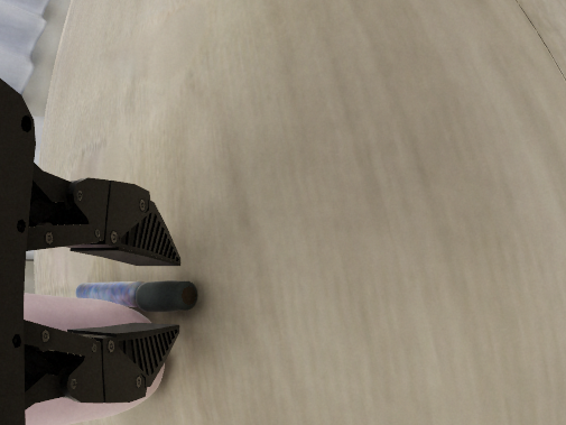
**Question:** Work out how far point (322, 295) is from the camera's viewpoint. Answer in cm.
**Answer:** Maybe 16.7 centimeters.

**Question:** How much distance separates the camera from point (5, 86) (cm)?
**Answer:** It's 6.6 centimeters away.

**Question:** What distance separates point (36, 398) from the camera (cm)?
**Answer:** Maybe 8.9 centimeters.

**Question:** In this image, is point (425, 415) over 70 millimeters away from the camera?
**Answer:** Yes.

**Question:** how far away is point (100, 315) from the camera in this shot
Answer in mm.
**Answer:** Roughly 189 millimeters.

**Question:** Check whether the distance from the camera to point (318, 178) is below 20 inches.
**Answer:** Yes.

